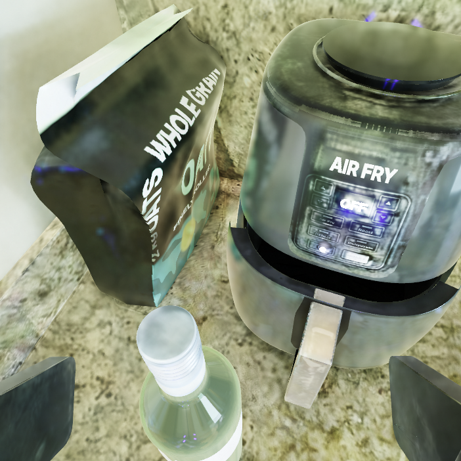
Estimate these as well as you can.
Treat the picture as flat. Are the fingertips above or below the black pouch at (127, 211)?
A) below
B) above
A
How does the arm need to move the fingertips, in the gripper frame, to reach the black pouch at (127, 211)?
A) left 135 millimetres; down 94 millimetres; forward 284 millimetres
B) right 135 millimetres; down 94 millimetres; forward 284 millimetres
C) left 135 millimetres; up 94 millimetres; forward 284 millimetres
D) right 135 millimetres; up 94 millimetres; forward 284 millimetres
C
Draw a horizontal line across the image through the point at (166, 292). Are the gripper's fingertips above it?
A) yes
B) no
B
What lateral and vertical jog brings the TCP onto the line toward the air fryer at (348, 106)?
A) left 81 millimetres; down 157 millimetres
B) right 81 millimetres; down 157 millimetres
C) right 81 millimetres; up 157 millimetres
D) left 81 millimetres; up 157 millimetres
C
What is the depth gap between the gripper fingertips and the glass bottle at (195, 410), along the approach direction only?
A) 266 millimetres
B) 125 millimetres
B
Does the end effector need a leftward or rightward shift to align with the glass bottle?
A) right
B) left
B
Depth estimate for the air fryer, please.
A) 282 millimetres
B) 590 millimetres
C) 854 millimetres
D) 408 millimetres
A
